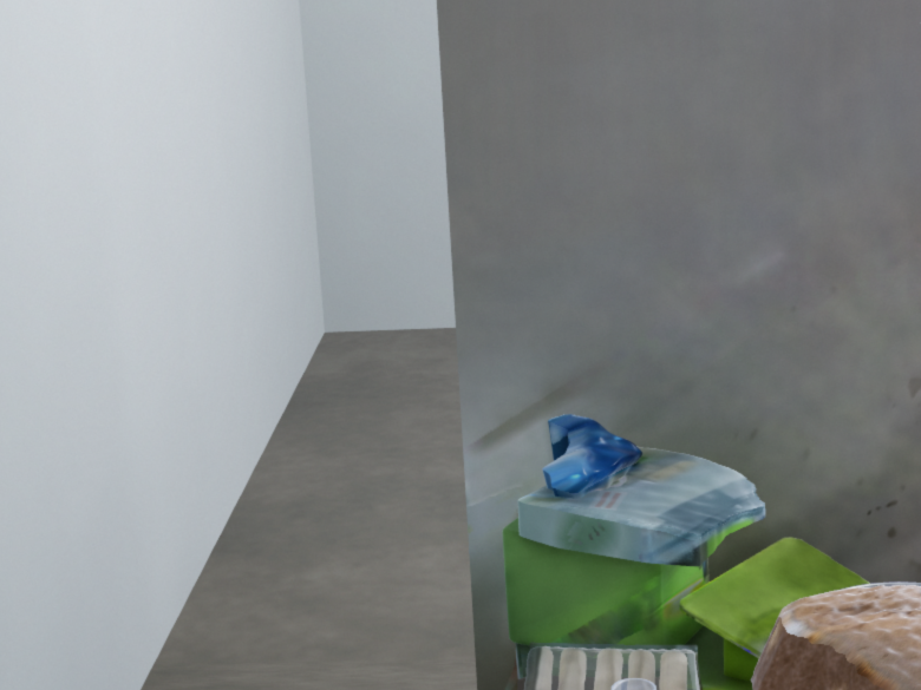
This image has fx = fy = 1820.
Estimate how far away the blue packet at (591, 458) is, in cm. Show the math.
Real span ~ 8.3 cm
Opposite edges: (552, 454), (635, 464)
Span in pixels = sqrt((635 - 552)**2 + (464 - 454)**2) = 84 px
Distance from the camera = focal length * real span / span in pixels = 1820 * 8.3 / 84 = 179.8 cm
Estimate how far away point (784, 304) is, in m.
1.78
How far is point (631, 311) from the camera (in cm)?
179.1
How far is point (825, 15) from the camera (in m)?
1.68
